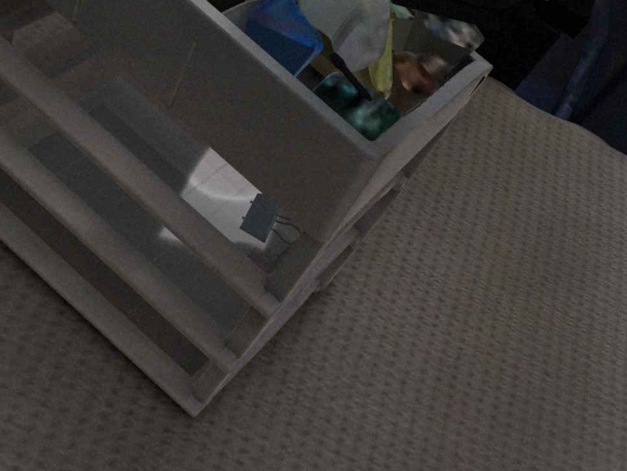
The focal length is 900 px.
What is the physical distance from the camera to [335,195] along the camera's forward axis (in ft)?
1.19

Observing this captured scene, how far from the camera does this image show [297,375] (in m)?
0.57

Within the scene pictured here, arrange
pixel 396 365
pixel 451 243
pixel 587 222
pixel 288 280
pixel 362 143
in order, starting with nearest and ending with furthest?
1. pixel 362 143
2. pixel 288 280
3. pixel 396 365
4. pixel 451 243
5. pixel 587 222

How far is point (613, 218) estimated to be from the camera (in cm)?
78.6

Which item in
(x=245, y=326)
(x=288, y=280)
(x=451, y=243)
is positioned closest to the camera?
(x=288, y=280)

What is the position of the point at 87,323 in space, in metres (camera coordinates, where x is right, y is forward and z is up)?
(-0.133, 0.530, -0.052)

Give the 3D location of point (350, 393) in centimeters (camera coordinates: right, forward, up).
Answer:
(2.3, 57.5, -10.1)

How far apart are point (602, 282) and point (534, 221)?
7.3cm

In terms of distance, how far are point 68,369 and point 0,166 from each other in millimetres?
119

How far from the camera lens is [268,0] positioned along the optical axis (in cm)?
38.8

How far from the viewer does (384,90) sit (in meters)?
0.42

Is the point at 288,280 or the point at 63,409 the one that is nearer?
the point at 288,280

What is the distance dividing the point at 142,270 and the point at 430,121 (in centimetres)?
18.3

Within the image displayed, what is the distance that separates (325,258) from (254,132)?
0.541 ft

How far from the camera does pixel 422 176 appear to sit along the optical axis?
0.71m

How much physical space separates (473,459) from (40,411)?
0.902 feet

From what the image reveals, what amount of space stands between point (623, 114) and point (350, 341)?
54.7 centimetres

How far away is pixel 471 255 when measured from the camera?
688 millimetres

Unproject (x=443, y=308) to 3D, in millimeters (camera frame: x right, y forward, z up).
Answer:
(94, 647, -52)

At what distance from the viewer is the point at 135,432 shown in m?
0.51

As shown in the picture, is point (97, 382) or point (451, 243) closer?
point (97, 382)

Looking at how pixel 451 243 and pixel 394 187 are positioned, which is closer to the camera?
pixel 394 187

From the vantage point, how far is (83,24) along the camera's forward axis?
0.40 metres
